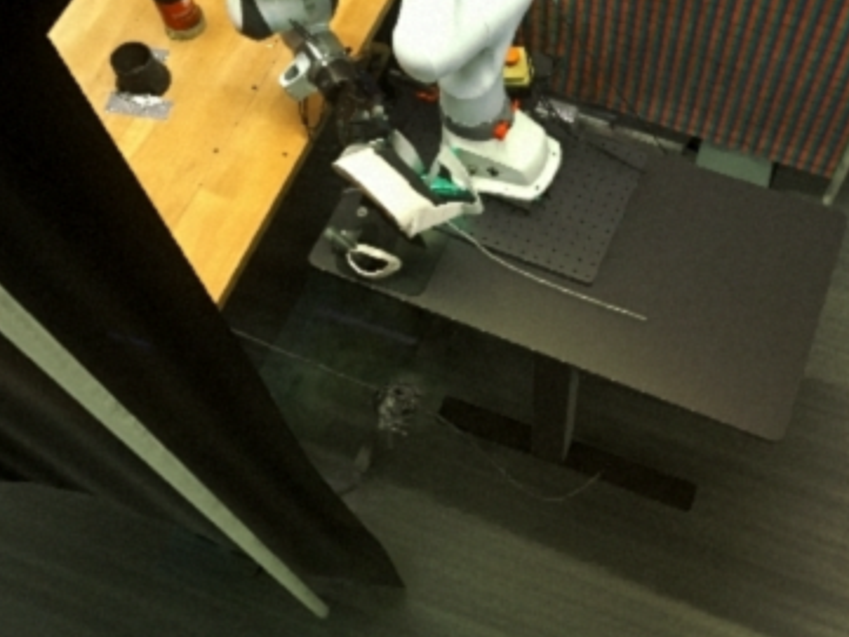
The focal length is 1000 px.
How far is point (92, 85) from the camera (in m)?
1.937
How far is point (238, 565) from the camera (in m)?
2.444
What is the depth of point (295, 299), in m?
2.729
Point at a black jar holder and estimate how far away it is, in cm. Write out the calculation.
Position in the image: (144, 85)
Opposite edges: (137, 117), (146, 45)
Size in pixels = sqrt((146 - 137)^2 + (117 - 45)^2) = 73 px
Real size: about 13.8 cm
Depth = focal length * real size / size in pixels = 1000 * 13.8 / 73 = 189.0 cm
